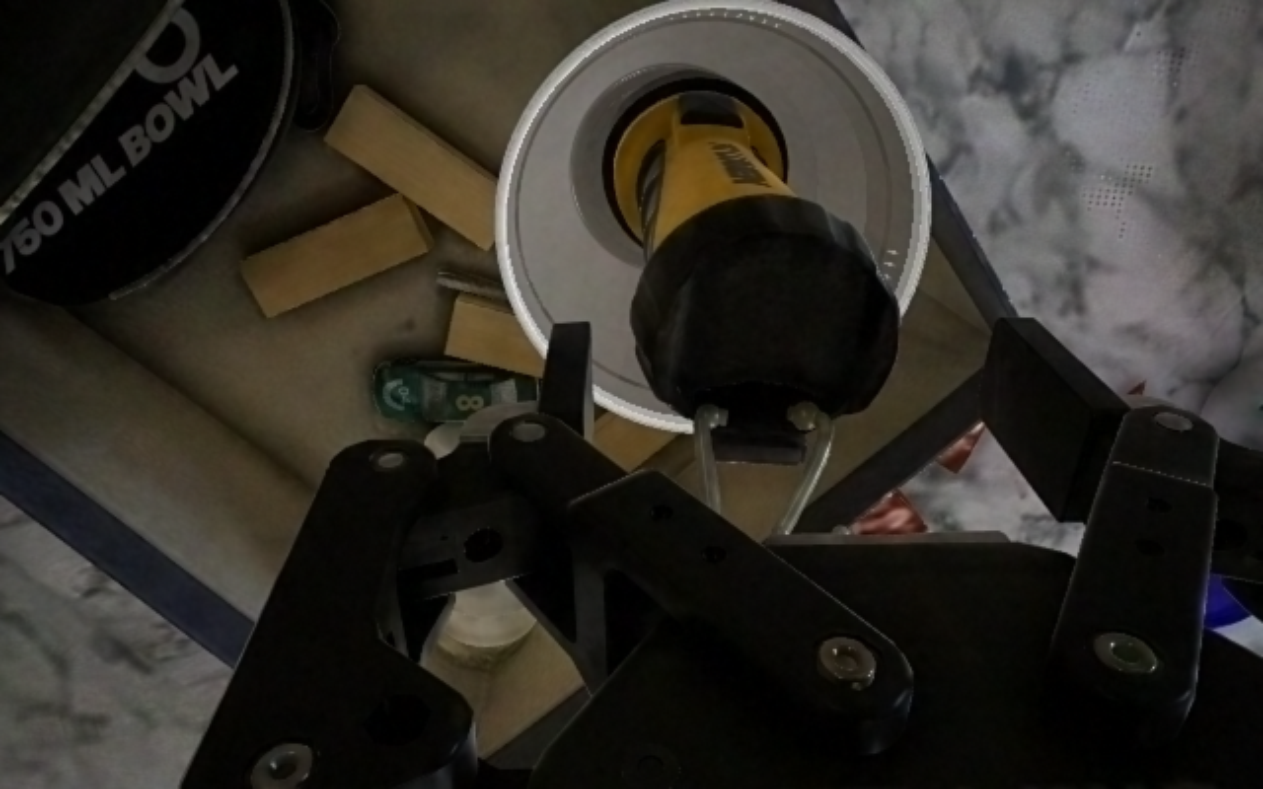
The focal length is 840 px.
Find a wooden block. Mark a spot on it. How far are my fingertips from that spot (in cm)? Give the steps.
Where the fingertips would meet: at (779, 344), depth ≈ 17.3 cm
Wooden block: at (375, 125), depth ≈ 32.5 cm
Ahead = object depth - fingertip depth = 32.5 - 17.3 = 15.2 cm
Right of the fingertips ≈ -12.9 cm
Down from the fingertips ≈ -9.4 cm
Distance = √(ahead² + right² + down²) = √(15.2² + (-12.9)² + (-9.4)²) = 22.0 cm
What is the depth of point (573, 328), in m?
0.154
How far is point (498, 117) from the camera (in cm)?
34.0
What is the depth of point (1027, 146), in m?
0.356
